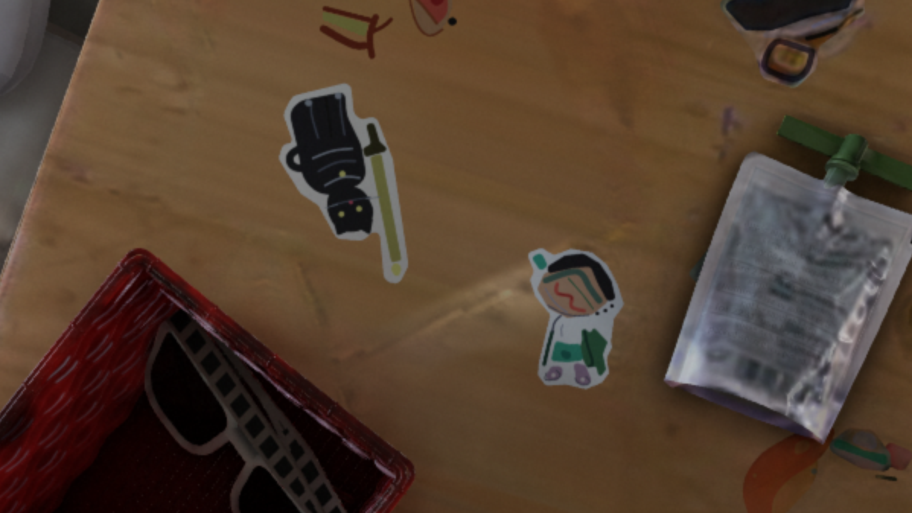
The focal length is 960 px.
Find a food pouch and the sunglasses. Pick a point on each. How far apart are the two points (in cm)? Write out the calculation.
Food pouch: pixel (783, 229), depth ≈ 41.2 cm
Sunglasses: pixel (276, 477), depth ≈ 38.1 cm
Difference across the image ≈ 23.6 cm
Depth difference = 41.2 - 38.1 = 3.1 cm
Distance = √(difference across the image² + depth difference²) = √(23.6² + 3.1²) = 23.8 cm
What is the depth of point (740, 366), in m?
0.394
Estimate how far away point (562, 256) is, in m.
0.430
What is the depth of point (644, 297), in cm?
42.7
